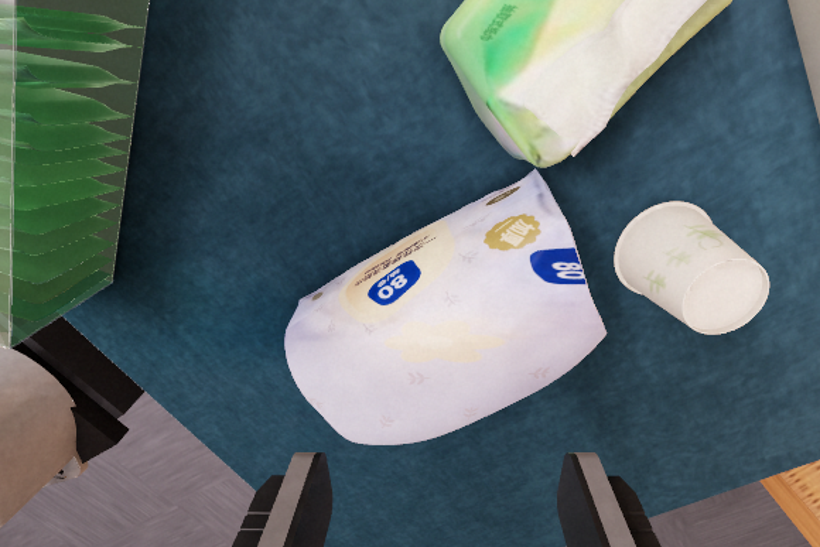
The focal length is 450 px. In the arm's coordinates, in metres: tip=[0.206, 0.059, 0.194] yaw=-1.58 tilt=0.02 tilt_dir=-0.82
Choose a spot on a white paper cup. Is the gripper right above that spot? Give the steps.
White paper cup: at (653, 242)
Spot straight below the gripper: (438, 239)
Offset right in the image ≈ 0.146 m
Offset up in the image ≈ -0.010 m
Image right, in the arm's axes = (cos(yaw), sin(yaw)) = (cos(-1.58), sin(-1.58)) = (-0.009, -1.000)
Image up, in the arm's axes = (-sin(yaw), cos(yaw)) = (1.000, -0.009)
Move = offset right × image right + offset up × image up = 0.146 × (-0.009, -1.000) + (-0.010) × (1.000, -0.009) = (-0.011, -0.146) m
Goal = tip + move = (0.206, 0.059) + (-0.011, -0.146) = (0.195, -0.087) m
Distance to move = √((-0.011)² + (-0.146)²) = 0.146 m
Lined up (within 0.02 m)? 0.146 ≥ 0.02, so no
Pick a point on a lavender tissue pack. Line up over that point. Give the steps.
Lavender tissue pack: at (397, 355)
Spot straight below the gripper: (438, 239)
Offset right in the image ≈ -0.025 m
Offset up in the image ≈ -0.053 m
Image right, in the arm's axes = (cos(yaw), sin(yaw)) = (cos(-1.58), sin(-1.58)) = (-0.009, -1.000)
Image up, in the arm's axes = (-sin(yaw), cos(yaw)) = (1.000, -0.009)
Move = offset right × image right + offset up × image up = -0.025 × (-0.009, -1.000) + (-0.053) × (1.000, -0.009) = (-0.053, 0.025) m
Goal = tip + move = (0.206, 0.059) + (-0.053, 0.025) = (0.153, 0.084) m
Distance to move = √((-0.053)² + 0.025²) = 0.059 m
Lined up to begin with (within 0.02 m)? 0.059 ≥ 0.02, so no
